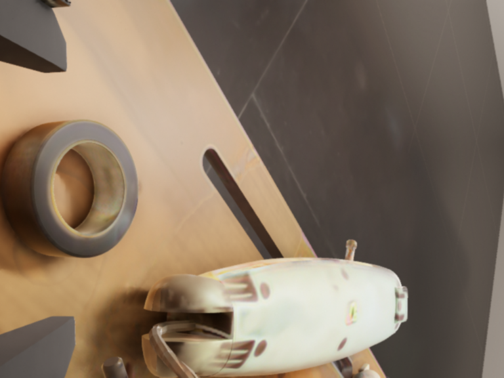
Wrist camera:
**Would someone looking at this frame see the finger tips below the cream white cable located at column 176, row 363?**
No.

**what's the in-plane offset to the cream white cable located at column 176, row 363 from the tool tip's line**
Move the gripper 2.5 cm right and 6.5 cm down.

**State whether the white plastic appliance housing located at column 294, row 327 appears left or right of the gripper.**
I'm going with right.

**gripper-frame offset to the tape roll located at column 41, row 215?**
Move 2.3 cm left, 0.9 cm down and 1.1 cm forward.

